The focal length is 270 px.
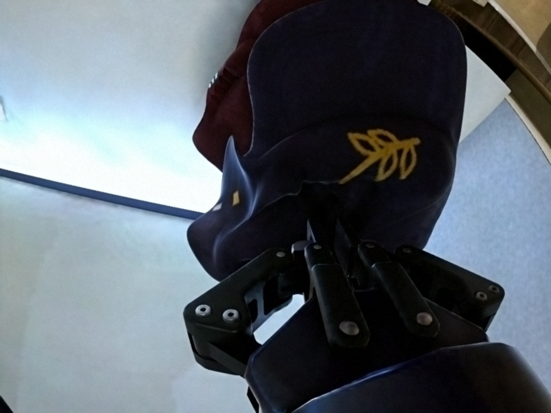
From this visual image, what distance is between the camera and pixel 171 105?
29.2 centimetres

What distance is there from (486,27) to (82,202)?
1.020 meters

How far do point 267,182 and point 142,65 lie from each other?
221mm

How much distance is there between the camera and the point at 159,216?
41.5 cm

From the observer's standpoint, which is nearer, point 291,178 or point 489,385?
point 489,385

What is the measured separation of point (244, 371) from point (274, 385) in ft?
0.060

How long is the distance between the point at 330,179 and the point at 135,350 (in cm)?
34.9

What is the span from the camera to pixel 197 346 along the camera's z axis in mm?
80

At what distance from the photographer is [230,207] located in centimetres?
19.6

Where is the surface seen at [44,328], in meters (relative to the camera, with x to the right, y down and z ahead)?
(-0.333, 0.176, 0.254)

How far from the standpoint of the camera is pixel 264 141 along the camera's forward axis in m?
0.160

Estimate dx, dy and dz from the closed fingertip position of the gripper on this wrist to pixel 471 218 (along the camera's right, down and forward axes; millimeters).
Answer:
(234, 0, 127)

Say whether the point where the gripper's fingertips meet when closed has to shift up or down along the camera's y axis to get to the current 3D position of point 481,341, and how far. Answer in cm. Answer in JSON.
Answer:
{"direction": "down", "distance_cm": 2.8}

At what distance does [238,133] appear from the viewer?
228 mm

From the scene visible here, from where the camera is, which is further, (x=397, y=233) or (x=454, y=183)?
(x=454, y=183)

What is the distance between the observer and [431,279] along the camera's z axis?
0.112 metres

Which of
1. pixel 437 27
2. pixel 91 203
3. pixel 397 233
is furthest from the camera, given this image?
pixel 91 203

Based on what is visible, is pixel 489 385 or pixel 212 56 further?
pixel 212 56

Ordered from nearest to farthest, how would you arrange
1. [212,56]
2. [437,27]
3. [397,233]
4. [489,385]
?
[489,385], [437,27], [397,233], [212,56]

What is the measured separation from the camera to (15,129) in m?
0.286

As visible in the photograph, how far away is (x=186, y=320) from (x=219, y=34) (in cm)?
25.1

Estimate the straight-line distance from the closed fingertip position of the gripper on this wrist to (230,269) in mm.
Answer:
69

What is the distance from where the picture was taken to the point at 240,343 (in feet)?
0.252

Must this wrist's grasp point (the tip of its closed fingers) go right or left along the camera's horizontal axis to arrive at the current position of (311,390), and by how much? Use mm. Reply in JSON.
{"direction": "left", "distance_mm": 24}

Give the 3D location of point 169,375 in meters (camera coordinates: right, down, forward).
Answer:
(-0.147, 0.235, 0.300)

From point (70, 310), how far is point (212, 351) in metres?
0.360

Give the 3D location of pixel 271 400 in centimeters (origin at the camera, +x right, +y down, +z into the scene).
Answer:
(-0.1, 4.8, 5.4)
